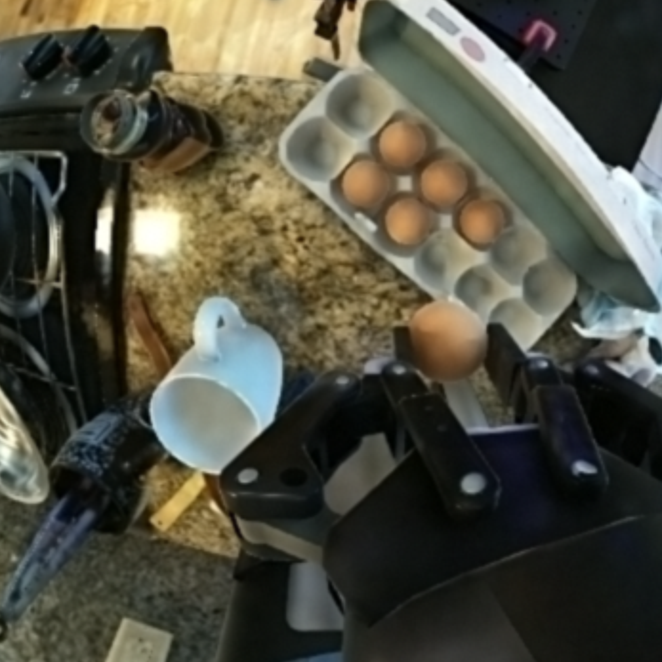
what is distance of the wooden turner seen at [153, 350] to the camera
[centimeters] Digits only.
36.8

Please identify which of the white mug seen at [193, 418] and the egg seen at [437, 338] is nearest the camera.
egg

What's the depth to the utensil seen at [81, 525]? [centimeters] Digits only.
25.0

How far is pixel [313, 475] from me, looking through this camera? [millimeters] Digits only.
80

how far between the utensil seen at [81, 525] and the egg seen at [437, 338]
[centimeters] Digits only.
32.0

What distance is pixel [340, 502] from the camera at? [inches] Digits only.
9.4

